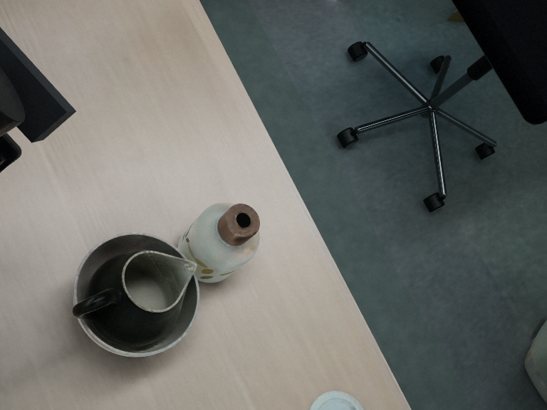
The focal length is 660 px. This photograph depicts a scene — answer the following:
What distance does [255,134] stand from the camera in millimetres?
801

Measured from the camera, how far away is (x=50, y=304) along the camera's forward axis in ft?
2.05

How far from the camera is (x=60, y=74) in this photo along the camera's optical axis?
0.72 metres

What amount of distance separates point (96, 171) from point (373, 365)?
0.38 m

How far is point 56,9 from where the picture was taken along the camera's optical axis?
0.75 metres

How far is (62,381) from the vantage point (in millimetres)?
603

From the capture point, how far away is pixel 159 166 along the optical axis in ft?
2.39

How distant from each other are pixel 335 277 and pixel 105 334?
0.953 feet

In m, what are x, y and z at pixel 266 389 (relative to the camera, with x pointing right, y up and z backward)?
(-0.008, -0.193, -0.685)

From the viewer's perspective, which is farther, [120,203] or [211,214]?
[120,203]

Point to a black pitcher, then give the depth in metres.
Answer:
(149, 305), 0.643 metres

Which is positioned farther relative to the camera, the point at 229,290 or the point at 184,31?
the point at 184,31

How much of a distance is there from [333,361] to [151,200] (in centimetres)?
26.9

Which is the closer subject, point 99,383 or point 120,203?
point 99,383

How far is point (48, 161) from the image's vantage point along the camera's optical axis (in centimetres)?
67.6

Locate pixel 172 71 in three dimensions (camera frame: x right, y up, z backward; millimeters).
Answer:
(-120, 159, -783)

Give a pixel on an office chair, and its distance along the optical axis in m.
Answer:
(509, 50), 1.460 m

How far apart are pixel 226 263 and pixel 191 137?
187mm

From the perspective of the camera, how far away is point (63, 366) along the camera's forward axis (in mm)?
608
